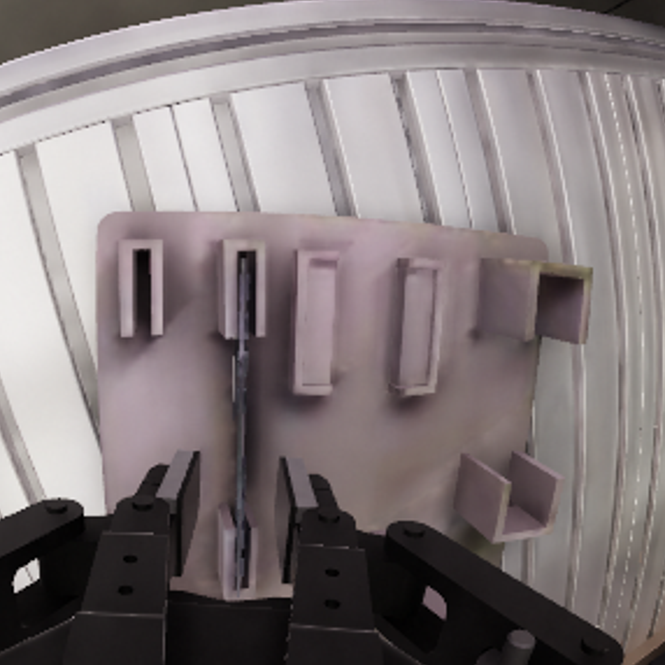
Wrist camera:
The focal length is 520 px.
<question>the depth at the dark memory module at (240, 373) in metres?</question>
<answer>0.176</answer>
<question>the depth at the surface at (494, 580) in metres?</question>
<answer>0.089</answer>
<question>the depth at the surface at (45, 24) in metres?</question>
<answer>0.759</answer>
<question>the depth at the surface at (231, 454) in metres?</question>
<answer>0.210</answer>
<question>the depth at the surface at (159, 619) in metres?</question>
<answer>0.057</answer>
<question>the depth at the surface at (273, 331) in metres?</question>
<answer>0.208</answer>
<question>In this picture, how far from the camera is the surface at (294, 396) in metres?</question>
<answer>0.215</answer>
